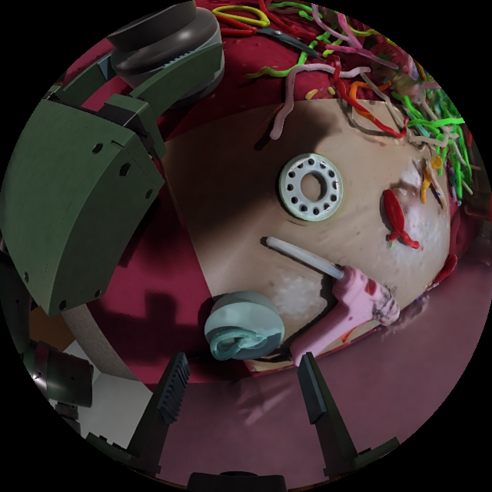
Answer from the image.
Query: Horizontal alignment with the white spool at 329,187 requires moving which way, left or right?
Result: My answer: right.
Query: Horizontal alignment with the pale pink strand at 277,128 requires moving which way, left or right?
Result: My answer: right.
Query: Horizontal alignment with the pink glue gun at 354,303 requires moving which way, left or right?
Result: My answer: right.
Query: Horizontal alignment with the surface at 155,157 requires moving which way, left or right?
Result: My answer: left.
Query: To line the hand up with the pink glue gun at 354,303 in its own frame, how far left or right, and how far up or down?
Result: The gripper should go 3.6 in to the right and 1.2 in up.
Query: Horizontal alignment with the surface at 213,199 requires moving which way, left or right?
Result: My answer: left.
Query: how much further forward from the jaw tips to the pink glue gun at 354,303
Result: 1.1 in in the pointing direction.
